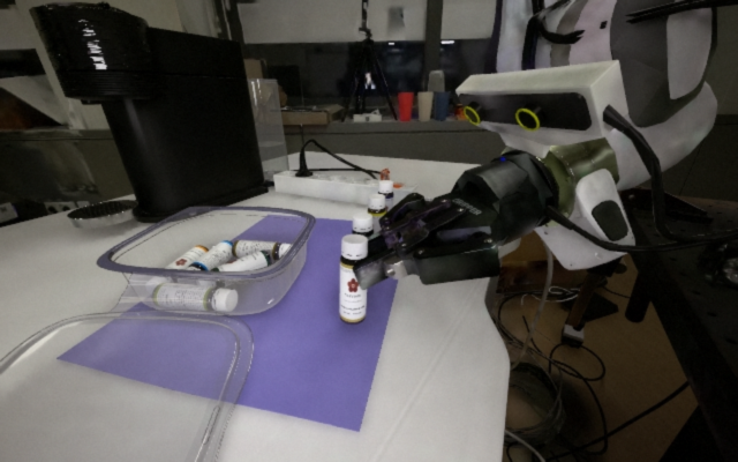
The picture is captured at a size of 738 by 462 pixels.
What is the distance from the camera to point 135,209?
0.478 m

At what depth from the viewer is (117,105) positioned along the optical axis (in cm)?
43.8

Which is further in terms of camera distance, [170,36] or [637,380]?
[637,380]

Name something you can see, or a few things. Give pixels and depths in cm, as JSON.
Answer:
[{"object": "black coffee machine", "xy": [200, 90], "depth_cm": 51.9}, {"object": "tripod", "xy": [368, 52], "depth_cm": 158.4}, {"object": "white power strip", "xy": [334, 191], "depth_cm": 58.7}, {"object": "white bottle", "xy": [349, 290], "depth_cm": 24.2}]

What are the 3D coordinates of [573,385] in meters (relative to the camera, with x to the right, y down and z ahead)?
(0.719, 0.541, 1.019)

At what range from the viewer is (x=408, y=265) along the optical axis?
0.226 metres

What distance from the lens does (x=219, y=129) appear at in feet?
1.847

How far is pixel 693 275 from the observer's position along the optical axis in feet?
0.872

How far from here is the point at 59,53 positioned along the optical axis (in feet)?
1.250

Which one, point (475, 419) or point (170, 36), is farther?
point (170, 36)

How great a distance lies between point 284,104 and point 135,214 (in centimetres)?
134.9

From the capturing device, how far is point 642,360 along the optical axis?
1105 millimetres

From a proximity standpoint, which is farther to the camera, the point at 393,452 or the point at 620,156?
the point at 620,156

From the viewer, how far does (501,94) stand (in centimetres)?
22.3

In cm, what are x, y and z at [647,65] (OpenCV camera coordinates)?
(20.0, -11.9, 20.8)

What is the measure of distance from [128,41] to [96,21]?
35 mm

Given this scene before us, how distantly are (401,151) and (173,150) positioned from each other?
130.8 cm

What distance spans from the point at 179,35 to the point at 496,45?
0.490 metres
